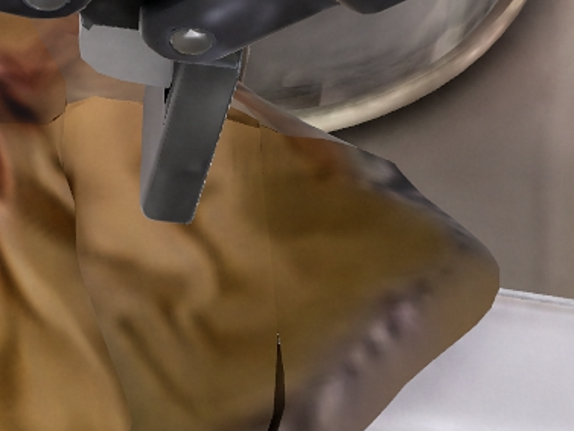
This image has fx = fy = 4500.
Quick sanity check: the spot at pixel x=6, y=146 more than 90 centimeters out from the camera? Write 1 for yes and 0 for no.
0
Work out how far the spot at pixel x=401, y=386 is from the spot at pixel x=376, y=308. Measure in centimetres.
Close to 1.2 centimeters.
how far is the spot at pixel x=522, y=383 from the spot at pixel x=518, y=232 in real life
Measure in centimetres.
It comes to 35.2 centimeters.
What's the camera depth reading for the spot at pixel x=500, y=300? Measure in centimetres.
Roughly 70.7 centimeters from the viewpoint.
What is the distance between the spot at pixel x=104, y=121 and the spot at pixel x=500, y=300, measured point to point? Measure in centimetres.
The distance is about 7.8 centimeters.
